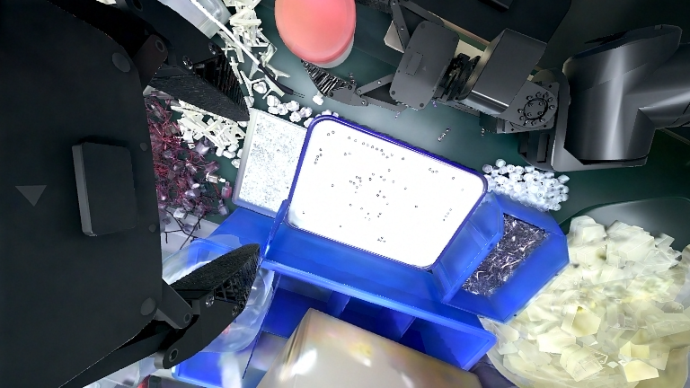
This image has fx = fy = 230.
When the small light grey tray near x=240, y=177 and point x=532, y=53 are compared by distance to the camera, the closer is point x=532, y=53.
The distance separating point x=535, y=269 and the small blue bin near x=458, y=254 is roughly 122 mm.
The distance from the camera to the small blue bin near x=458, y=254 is 410 mm.
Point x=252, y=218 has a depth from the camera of 410 mm.
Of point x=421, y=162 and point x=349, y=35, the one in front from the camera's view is point x=349, y=35.
